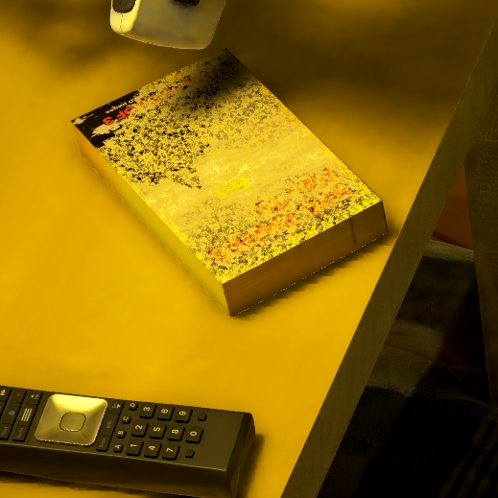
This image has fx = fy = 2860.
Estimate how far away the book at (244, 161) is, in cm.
173.1
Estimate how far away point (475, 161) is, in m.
1.940
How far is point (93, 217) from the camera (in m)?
1.679
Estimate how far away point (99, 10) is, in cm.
181.1
